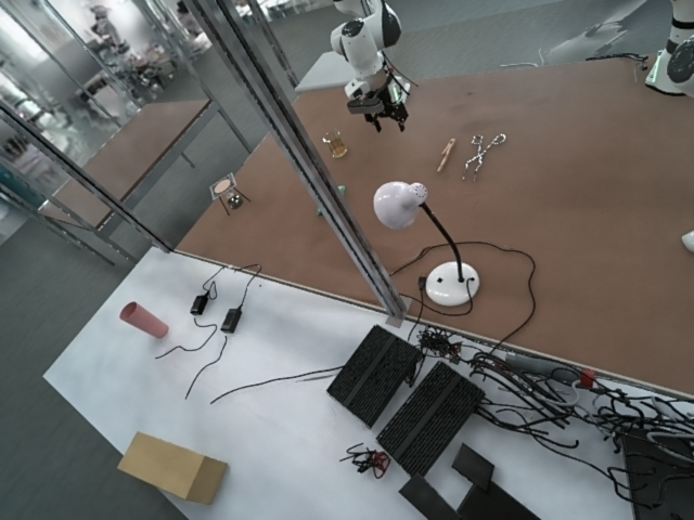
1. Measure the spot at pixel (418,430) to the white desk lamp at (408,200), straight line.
51.3 cm
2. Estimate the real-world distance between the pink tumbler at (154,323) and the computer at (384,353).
90.2 cm
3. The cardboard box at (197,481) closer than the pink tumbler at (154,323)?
yes
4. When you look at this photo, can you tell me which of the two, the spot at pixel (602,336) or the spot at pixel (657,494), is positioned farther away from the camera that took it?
the spot at pixel (602,336)
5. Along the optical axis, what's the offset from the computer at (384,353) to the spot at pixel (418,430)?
-14.4 cm
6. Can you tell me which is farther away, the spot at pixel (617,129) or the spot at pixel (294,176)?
the spot at pixel (294,176)
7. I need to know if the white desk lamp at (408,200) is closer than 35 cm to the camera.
no
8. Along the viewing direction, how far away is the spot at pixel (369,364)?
100.5 cm
